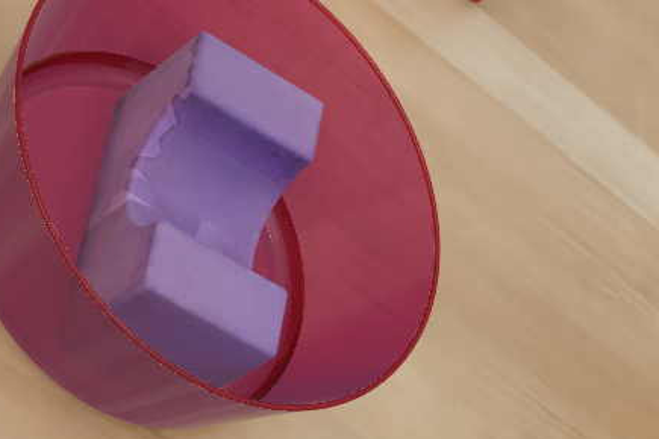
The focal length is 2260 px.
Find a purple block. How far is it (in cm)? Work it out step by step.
Pixel: (194, 117)
Opposite edges: (96, 180), (264, 222)
Size in pixels = √((264 - 96)² + (222 - 180)²) = 173 px
Physical size ≈ 4.2 cm
Distance = focal length · physical size / size in pixels = 2260 · 4.2 / 173 = 54.9 cm
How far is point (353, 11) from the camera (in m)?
0.63
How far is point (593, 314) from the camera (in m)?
0.64
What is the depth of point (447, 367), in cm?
59.9
